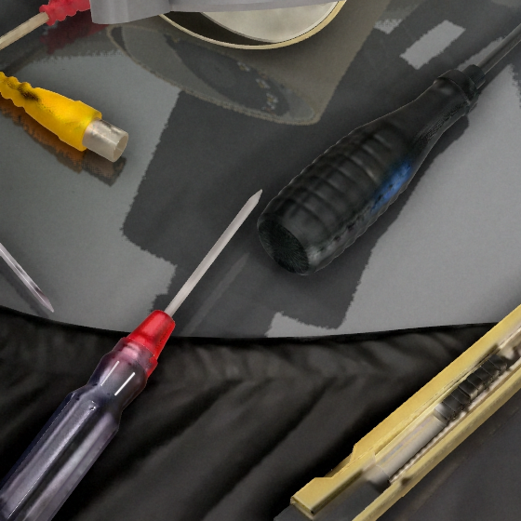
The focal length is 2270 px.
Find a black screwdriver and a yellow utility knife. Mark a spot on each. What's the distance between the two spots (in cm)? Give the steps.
Black screwdriver: at (332, 212), depth ≈ 62.7 cm
Yellow utility knife: at (403, 433), depth ≈ 61.1 cm
Gap in the image plane ≈ 6.3 cm
Depth gap = 62.7 - 61.1 = 1.6 cm
Distance = sqrt(gap in the image plane^2 + depth gap^2) = sqrt(6.3^2 + 1.6^2) = 6.5 cm
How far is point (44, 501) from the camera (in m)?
0.581
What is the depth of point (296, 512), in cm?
59.4
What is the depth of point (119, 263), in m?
0.637
